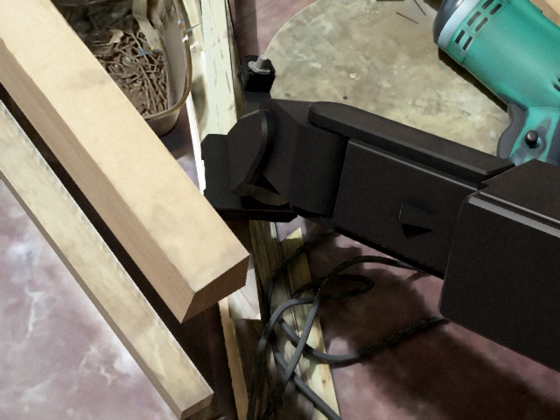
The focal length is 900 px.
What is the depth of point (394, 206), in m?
0.583
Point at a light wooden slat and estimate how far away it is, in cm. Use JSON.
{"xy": [219, 64], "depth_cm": 88.8}
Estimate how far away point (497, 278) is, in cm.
50.9
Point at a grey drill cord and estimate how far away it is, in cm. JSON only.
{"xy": [279, 310], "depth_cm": 83.7}
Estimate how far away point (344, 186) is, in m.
0.604
